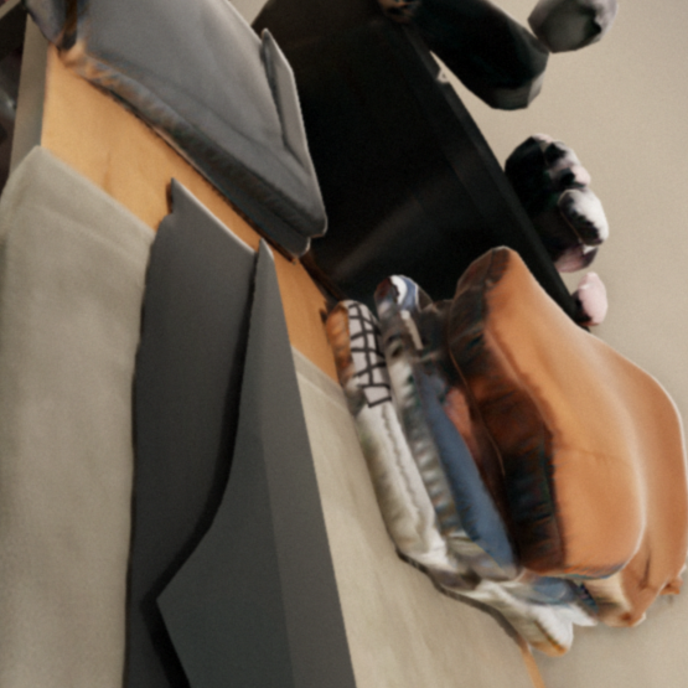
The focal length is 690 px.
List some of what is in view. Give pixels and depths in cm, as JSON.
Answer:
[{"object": "folded grey trousers", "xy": [132, 37], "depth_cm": 31.5}, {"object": "folded blue garment", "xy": [465, 516], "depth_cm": 36.8}, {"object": "folded orange garment", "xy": [586, 449], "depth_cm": 38.0}, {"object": "black bag", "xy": [515, 73], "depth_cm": 48.5}]

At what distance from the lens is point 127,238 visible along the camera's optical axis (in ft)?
0.91

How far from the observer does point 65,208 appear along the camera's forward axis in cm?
24.4

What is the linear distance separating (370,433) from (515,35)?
289mm

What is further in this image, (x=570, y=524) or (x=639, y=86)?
(x=639, y=86)

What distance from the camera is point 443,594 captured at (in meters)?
0.41

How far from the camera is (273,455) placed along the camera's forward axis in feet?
0.90

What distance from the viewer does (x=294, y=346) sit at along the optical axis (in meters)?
0.40

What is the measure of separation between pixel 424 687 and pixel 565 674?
22.9 centimetres

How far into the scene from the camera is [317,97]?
0.52 metres

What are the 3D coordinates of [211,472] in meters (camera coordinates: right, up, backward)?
(-0.048, -0.045, -0.243)

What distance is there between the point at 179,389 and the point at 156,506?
0.178ft

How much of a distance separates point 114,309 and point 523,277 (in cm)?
26.2

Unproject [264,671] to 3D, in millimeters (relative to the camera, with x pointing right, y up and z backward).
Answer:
(-24, -94, -201)

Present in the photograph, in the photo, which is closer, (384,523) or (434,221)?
(384,523)

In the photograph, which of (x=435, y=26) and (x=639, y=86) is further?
(x=639, y=86)

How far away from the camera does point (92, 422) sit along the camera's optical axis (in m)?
0.20

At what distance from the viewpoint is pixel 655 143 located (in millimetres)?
678
